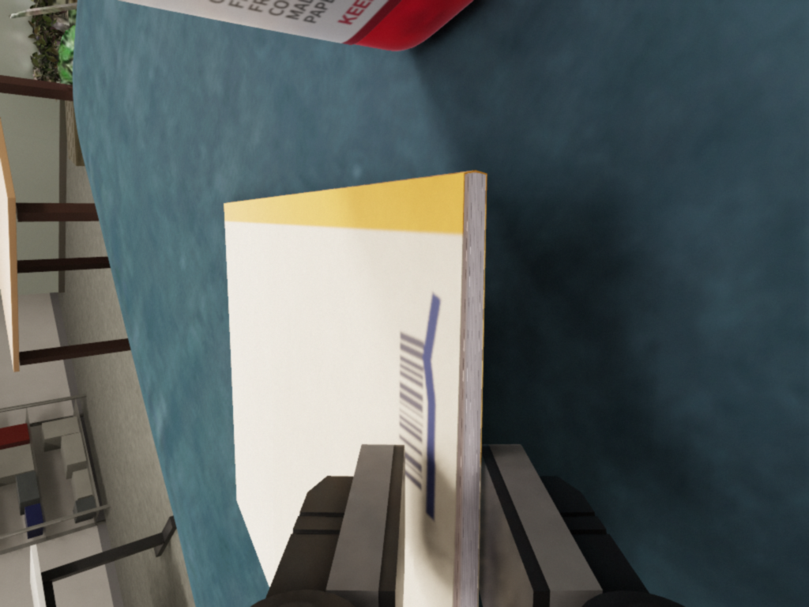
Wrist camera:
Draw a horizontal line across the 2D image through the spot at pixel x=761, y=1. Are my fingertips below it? yes
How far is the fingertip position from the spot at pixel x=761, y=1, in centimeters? 9.4 cm
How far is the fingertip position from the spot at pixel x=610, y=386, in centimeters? 4.9 cm
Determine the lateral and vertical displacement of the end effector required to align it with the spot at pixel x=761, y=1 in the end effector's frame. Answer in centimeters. 4.9 cm right and 7.8 cm up
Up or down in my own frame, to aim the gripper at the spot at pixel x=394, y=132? up
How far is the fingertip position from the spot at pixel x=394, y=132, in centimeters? 11.2 cm
